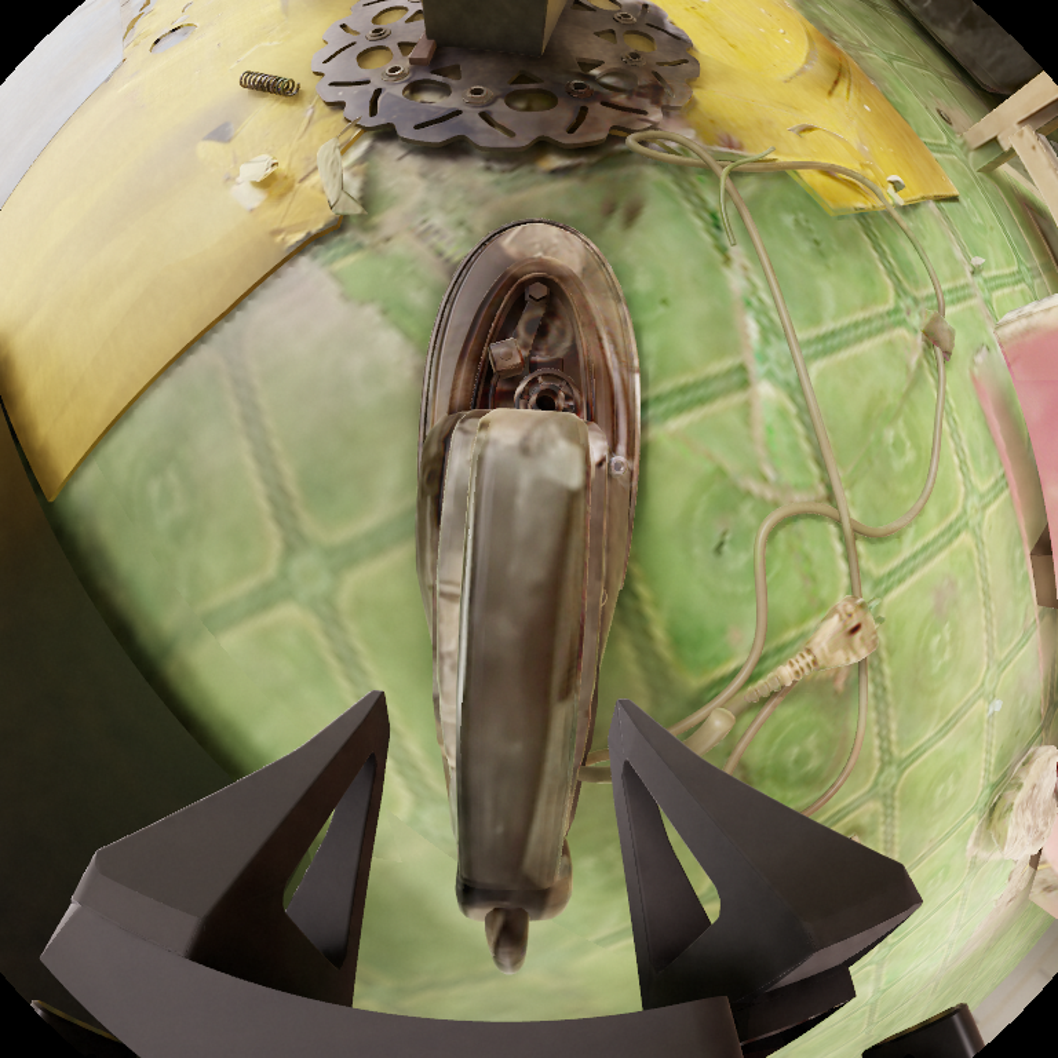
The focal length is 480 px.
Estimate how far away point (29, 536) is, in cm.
14.7
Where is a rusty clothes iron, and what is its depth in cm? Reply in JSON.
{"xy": [510, 539], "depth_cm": 10.2}
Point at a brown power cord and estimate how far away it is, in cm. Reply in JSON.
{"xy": [850, 637], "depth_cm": 20.3}
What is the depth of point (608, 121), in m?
0.21
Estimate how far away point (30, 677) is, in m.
0.11
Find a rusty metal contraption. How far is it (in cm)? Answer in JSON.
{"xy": [477, 37], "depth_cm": 19.0}
